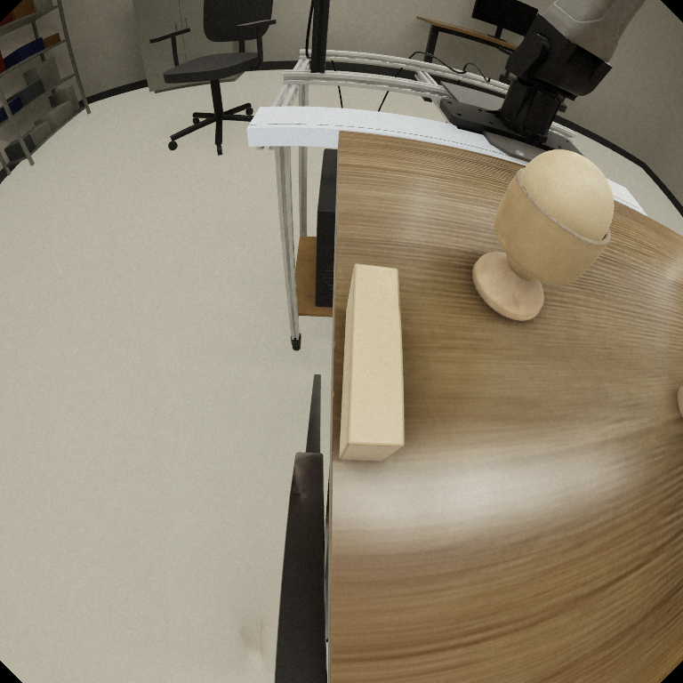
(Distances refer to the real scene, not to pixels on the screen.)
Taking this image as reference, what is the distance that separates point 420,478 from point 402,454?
1.1 cm

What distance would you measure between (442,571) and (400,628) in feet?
0.082

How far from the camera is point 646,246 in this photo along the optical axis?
20.2 cm

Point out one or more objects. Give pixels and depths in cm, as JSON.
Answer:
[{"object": "wooden egg cup", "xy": [553, 250], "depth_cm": 9.5}, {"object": "wooden block", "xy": [381, 365], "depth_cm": 9.0}]

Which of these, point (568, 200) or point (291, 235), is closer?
point (568, 200)

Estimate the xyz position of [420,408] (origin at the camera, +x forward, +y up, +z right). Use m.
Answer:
(0.115, -0.025, 0.029)

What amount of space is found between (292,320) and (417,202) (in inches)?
24.36

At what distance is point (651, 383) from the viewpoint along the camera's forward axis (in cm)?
12.8

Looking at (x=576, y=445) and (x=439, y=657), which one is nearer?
(x=439, y=657)

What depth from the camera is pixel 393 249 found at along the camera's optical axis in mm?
153

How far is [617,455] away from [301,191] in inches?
32.91

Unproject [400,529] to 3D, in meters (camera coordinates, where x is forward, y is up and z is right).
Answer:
(0.093, -0.063, 0.020)

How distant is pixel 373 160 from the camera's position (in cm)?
19.5

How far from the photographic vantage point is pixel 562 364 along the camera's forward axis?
12.9cm

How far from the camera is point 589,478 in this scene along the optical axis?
4.04 inches

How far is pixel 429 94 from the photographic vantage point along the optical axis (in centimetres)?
37.1

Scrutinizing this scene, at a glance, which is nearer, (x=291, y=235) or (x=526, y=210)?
(x=526, y=210)

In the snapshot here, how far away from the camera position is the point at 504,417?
11.5 cm
